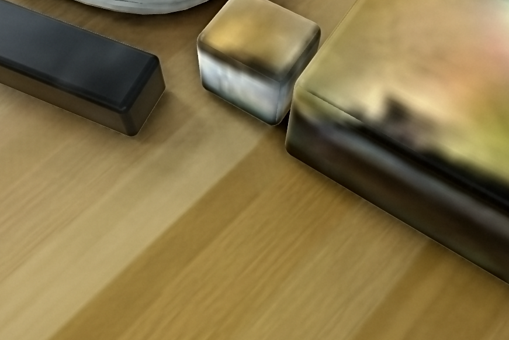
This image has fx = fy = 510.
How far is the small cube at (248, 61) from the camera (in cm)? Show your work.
True size ≈ 3.8 cm
Edge pixels: (229, 103), (276, 4)
Size in the image = √((276 − 229)² + (103 − 4)²) = 110 px
Depth = focal length × true size ÷ size in the image = 510 × 3.8 ÷ 110 = 17.6 cm
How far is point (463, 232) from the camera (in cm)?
14.7
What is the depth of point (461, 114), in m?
0.136
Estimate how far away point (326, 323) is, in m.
0.155
